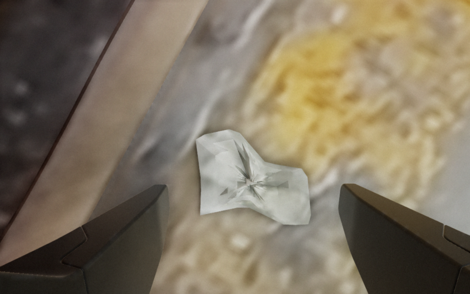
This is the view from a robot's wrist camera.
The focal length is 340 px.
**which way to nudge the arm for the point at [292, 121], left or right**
Right.

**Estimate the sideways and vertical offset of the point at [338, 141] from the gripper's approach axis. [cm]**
Right 3.0 cm / up 1.5 cm.

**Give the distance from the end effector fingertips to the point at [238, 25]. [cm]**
6.0 cm.

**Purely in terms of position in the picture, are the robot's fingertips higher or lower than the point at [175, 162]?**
Lower.

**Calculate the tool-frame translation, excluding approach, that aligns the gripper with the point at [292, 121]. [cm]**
Right 1.4 cm / up 2.1 cm.

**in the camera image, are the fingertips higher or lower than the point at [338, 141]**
Lower.

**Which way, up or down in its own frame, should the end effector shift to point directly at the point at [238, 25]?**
Up.

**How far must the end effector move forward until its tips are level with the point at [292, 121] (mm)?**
17 mm.

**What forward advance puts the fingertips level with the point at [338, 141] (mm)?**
14 mm.

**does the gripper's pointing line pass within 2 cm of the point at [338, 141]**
No.

